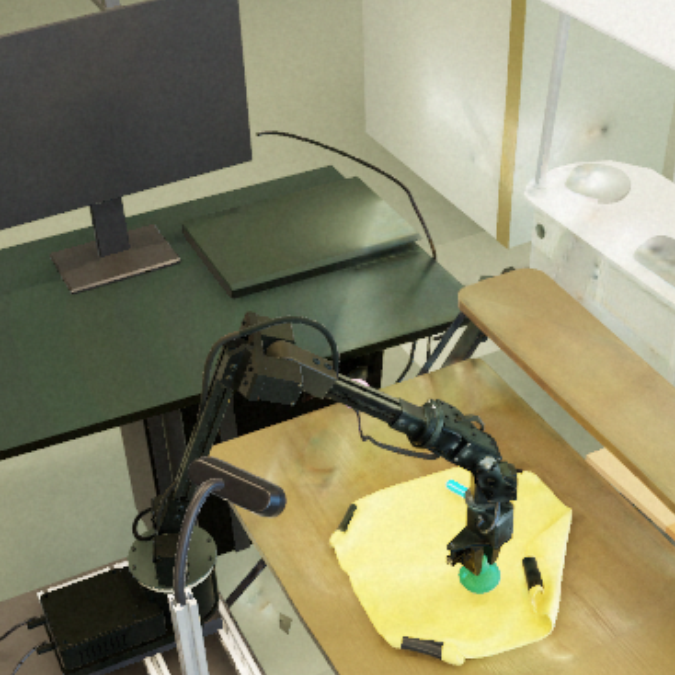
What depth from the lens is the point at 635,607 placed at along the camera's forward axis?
1.37 metres

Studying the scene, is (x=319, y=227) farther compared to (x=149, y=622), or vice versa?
(x=319, y=227)

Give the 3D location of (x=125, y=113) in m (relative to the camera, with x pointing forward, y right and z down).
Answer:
(2.043, -0.361, -0.382)

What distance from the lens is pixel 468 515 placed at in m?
1.31

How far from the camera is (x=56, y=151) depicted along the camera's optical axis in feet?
6.62

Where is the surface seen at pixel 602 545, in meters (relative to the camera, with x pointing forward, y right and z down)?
(1.454, 0.316, 0.250)

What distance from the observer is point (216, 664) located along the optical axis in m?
1.32

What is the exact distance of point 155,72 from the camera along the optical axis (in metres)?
2.03

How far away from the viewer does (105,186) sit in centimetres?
209.5

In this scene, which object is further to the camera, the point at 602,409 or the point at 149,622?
the point at 602,409

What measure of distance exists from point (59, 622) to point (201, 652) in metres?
0.31

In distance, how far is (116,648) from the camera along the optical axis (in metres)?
1.27

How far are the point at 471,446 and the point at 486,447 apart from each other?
0.053 feet

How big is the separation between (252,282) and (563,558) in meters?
0.84

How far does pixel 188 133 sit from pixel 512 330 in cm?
79.5

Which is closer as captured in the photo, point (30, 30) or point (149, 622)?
point (149, 622)

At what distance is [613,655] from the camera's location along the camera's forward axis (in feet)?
4.32
